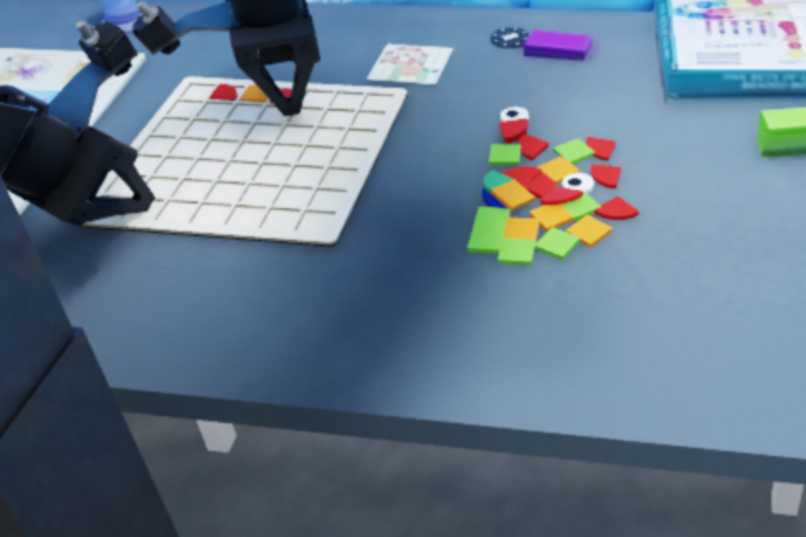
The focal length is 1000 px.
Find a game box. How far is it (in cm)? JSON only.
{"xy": [787, 48], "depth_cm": 91.4}
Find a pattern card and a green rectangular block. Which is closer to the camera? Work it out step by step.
Pattern card: pixel (392, 65), depth ~ 96.5 cm
Green rectangular block: pixel (800, 134), depth ~ 82.2 cm
Comparison: 82.2 < 96.5
Closer: green rectangular block
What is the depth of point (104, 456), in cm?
47.1
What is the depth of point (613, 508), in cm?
144.9
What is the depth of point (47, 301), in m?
0.422
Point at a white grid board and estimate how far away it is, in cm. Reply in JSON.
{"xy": [332, 156], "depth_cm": 84.7}
